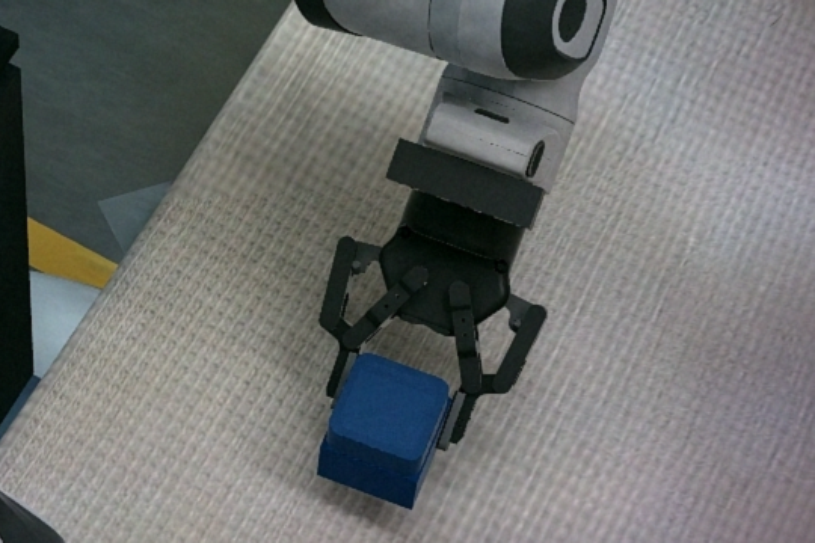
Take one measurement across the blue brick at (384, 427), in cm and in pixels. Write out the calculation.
Physical size ≈ 8.3 cm
Edge pixels: (361, 491), (408, 366)
Size in the image = sqrt((408 - 361)^2 + (491 - 366)^2) = 134 px
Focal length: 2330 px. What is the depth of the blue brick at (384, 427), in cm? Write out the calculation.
Depth = focal length * physical size / size in the image = 2330 * 8.3 / 134 = 144.3 cm
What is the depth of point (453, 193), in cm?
136.6
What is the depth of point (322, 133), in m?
1.606
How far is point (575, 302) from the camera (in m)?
1.558
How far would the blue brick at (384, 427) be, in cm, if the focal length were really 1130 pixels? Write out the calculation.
Depth = focal length * physical size / size in the image = 1130 * 8.3 / 134 = 70.0 cm
